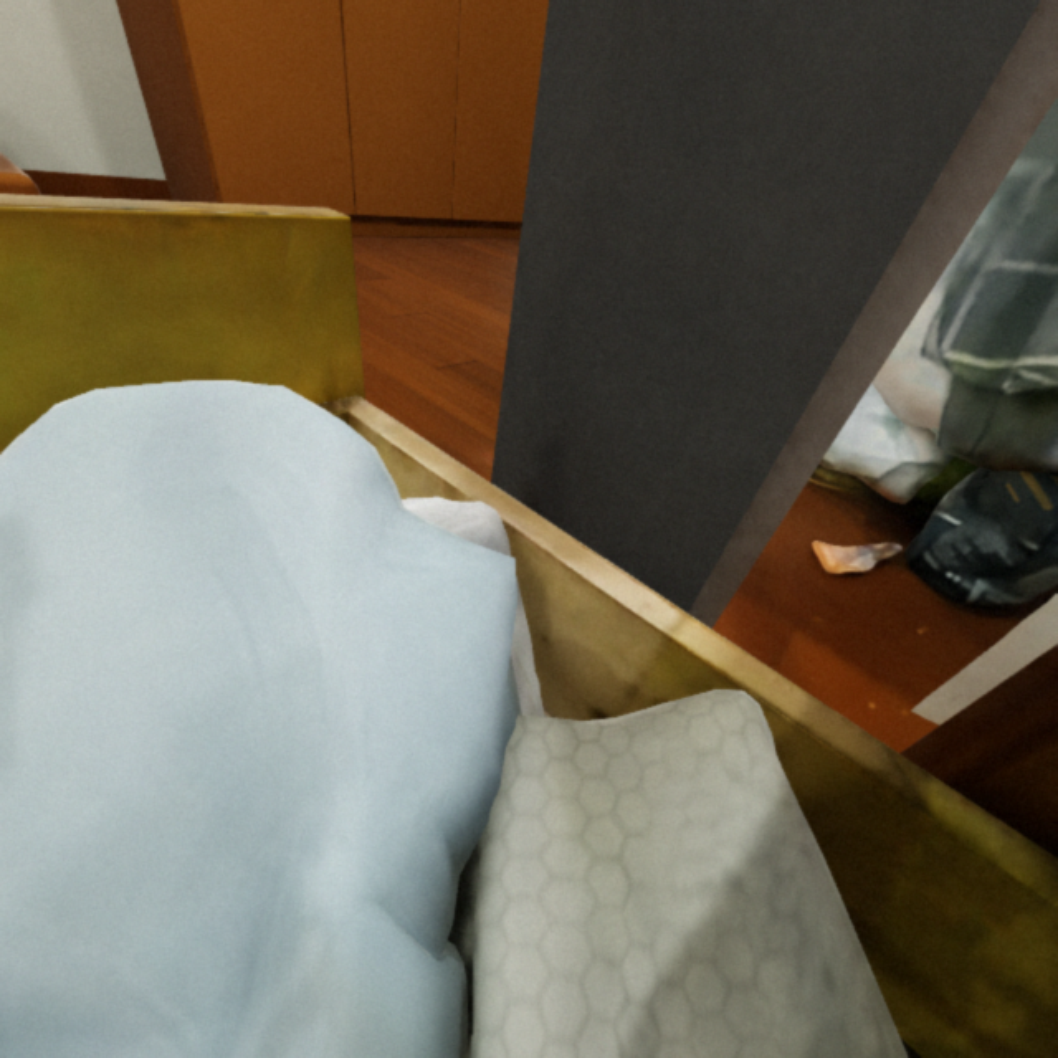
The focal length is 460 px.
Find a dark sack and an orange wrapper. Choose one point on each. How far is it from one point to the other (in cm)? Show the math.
Dark sack: at (969, 549), depth ≈ 64.4 cm
Orange wrapper: at (830, 561), depth ≈ 68.5 cm
Offset in the image plane ≈ 16.7 cm
Depth offset = 68.5 - 64.4 = 4.1 cm
Distance = √(offset in the image plane² + depth offset²) = √(16.7² + 4.1²) = 17.2 cm
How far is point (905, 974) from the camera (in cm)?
10.6
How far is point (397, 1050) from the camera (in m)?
0.058
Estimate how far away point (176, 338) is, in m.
0.130
